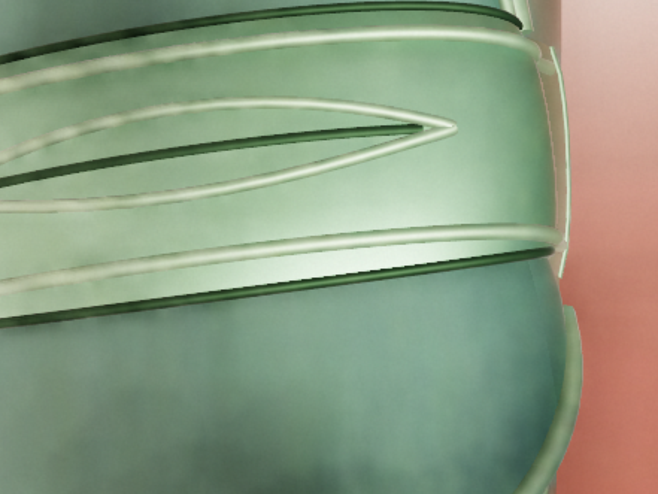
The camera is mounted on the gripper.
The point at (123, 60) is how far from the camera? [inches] Around 5.4 in.
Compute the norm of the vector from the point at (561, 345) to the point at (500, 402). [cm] Roughly 1.1 cm.
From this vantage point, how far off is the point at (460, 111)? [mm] It's about 137 mm away.
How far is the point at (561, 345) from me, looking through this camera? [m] That's 0.137 m.
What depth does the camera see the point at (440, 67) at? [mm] About 137 mm from the camera.
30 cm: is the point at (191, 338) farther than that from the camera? No
